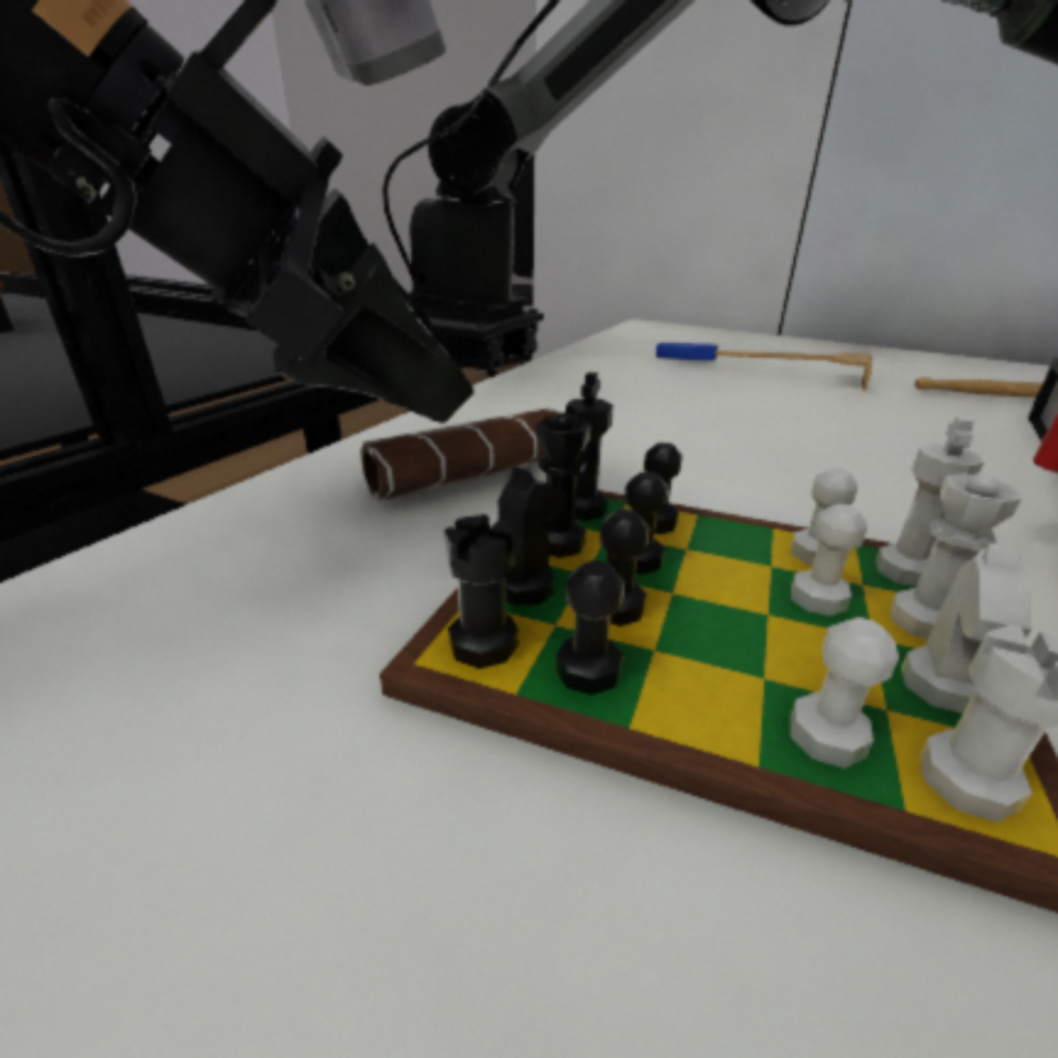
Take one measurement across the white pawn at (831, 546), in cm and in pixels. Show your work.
True size ≈ 4.2 cm
Edge pixels: (816, 612), (841, 504)
Size in pixels = √((841 - 816)² + (612 - 504)²) = 111 px
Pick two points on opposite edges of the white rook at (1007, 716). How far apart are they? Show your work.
True size ≈ 5.0 cm
Edge pixels: (953, 807), (1055, 637)
Size in pixels = √((1055 - 953)² + (807 - 637)²) = 198 px
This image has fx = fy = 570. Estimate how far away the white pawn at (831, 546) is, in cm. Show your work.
Distance = focal length · true size / size in pixels = 570 · 4.2 / 111 = 21.6 cm
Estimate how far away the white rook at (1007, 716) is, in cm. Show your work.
Distance = focal length · true size / size in pixels = 570 · 5.0 / 198 = 14.4 cm
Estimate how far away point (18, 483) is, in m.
0.310
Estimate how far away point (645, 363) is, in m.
0.608
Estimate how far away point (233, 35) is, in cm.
16.8
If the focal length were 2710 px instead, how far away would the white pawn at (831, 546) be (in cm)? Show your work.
Distance = focal length · true size / size in pixels = 2710 · 4.2 / 111 = 102.5 cm
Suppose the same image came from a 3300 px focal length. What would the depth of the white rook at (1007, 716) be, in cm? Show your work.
Distance = focal length · true size / size in pixels = 3300 · 5.0 / 198 = 83.3 cm
